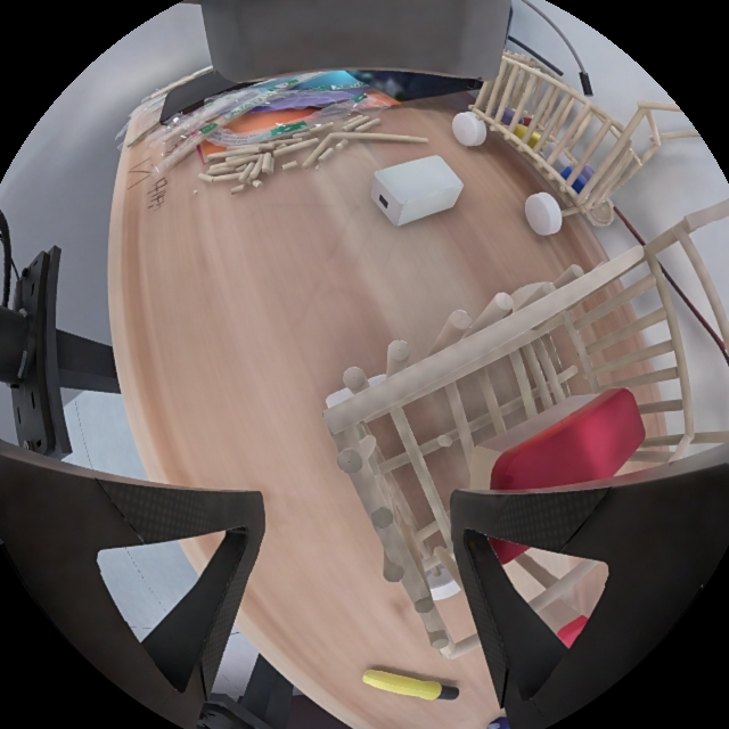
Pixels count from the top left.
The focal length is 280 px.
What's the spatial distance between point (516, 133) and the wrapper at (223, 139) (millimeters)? 227
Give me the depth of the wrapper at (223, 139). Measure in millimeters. 156
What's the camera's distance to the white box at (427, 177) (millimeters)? 138
